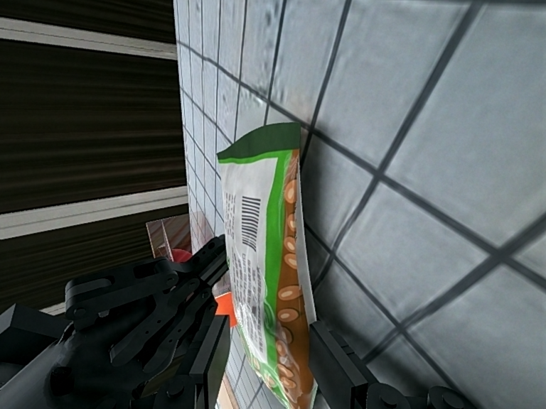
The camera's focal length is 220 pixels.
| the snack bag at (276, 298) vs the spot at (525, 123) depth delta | 6 centimeters |
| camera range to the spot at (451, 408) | 6 centimeters |
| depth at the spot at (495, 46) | 5 centimeters |
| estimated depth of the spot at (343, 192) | 9 centimeters |
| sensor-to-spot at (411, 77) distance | 6 centimeters |
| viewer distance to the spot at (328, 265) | 11 centimeters |
